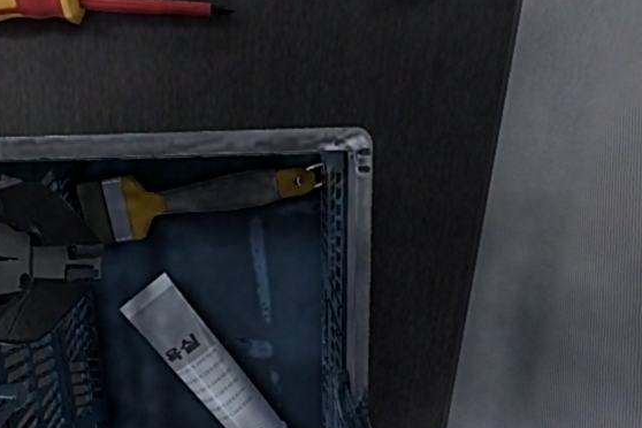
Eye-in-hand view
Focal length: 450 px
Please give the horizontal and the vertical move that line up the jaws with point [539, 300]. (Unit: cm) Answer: right 21.7, down 2.2
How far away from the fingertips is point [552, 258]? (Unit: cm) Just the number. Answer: 25.2
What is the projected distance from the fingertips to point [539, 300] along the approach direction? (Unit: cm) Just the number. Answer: 13.4
